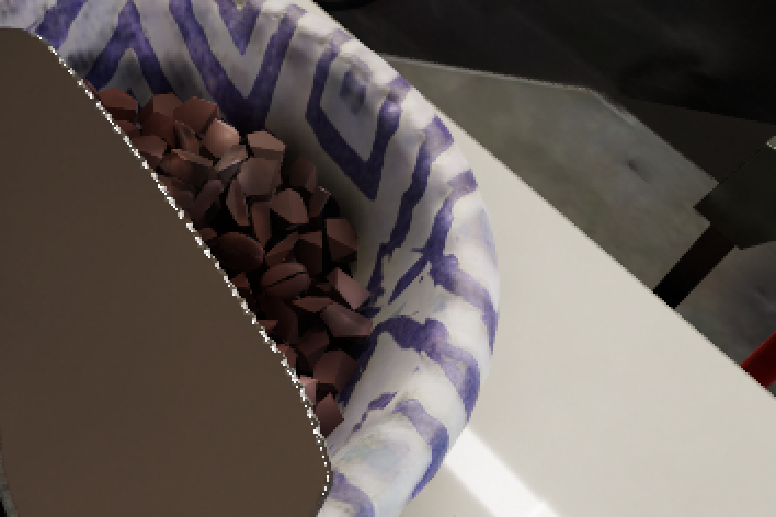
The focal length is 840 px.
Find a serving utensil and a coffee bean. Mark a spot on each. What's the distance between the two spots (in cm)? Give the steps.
Serving utensil: at (108, 288), depth ~ 13.4 cm
Coffee bean: at (288, 281), depth ~ 17.5 cm
Gap across the image ~ 2.8 cm
Depth gap = 17.5 - 13.4 = 4.1 cm
Straight-line distance = sqrt(gap across the image**2 + depth gap**2) = sqrt(2.8**2 + 4.1**2) = 5.0 cm
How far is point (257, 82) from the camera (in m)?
0.190
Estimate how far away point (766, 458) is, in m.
0.189
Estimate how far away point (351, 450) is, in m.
0.137
